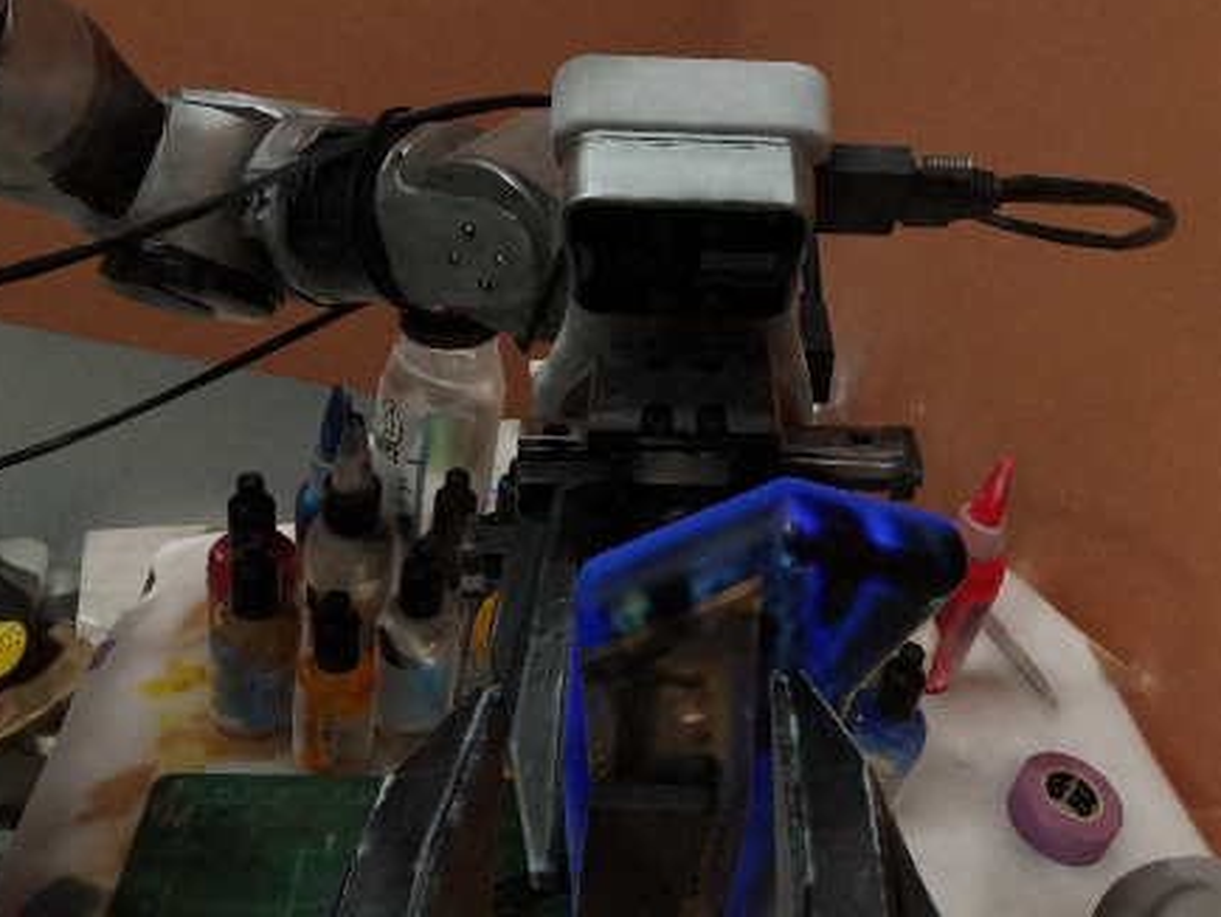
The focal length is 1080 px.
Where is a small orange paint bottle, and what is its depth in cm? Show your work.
Location: (327, 718)
Opposite edges: (293, 713), (373, 713)
Apparent size = 373 − 293 = 80 px
Real size ≈ 2.8 cm
Depth = focal length × real size / apparent size = 1080 × 2.8 / 80 = 37.8 cm
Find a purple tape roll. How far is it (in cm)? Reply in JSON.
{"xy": [1039, 825], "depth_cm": 44.0}
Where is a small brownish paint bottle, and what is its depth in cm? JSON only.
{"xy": [246, 715], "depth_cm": 40.5}
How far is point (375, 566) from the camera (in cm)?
40.8
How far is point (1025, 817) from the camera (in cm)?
44.6
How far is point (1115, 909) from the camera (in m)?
0.37
